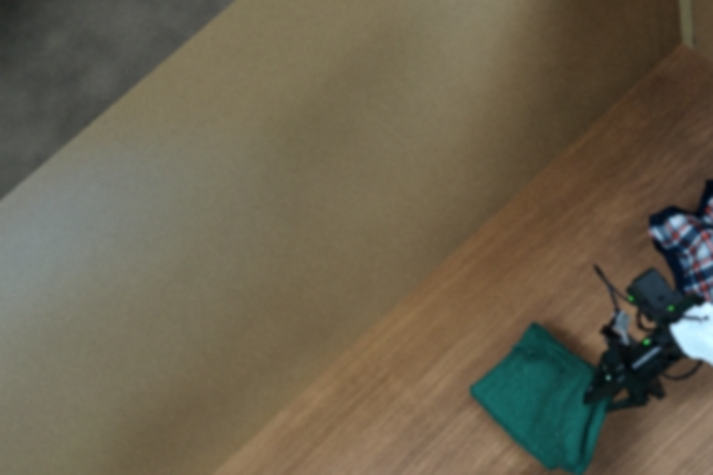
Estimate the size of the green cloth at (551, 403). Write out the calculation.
True span: about 17.8 cm
Edge pixels: (515, 442), (591, 363)
Span in the image = sqrt((591 - 515)^2 + (442 - 363)^2) = 110 px
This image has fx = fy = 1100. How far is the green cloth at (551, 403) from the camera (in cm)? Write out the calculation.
Depth = focal length * true span / span in the image = 1100 * 17.8 / 110 = 178.0 cm
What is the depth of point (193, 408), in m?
1.693
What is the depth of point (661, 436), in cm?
171.8
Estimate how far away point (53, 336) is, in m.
1.374
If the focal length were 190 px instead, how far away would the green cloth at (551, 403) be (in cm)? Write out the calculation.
Depth = focal length * true span / span in the image = 190 * 17.8 / 110 = 30.7 cm
